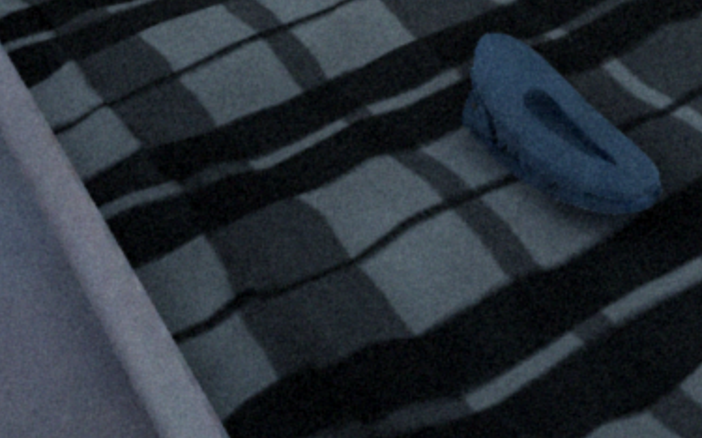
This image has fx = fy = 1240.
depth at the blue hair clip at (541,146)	18.5 centimetres
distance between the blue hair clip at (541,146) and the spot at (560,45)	4.1 centimetres
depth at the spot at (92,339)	17.2 centimetres
